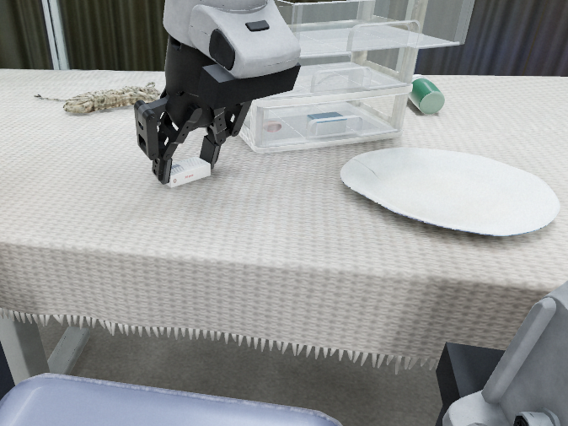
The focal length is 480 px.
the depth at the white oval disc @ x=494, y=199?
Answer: 55.2cm.
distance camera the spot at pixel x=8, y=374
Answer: 39.2cm.
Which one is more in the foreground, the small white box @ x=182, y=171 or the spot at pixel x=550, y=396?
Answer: The spot at pixel x=550, y=396.
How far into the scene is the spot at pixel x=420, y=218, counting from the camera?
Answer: 47.8cm.
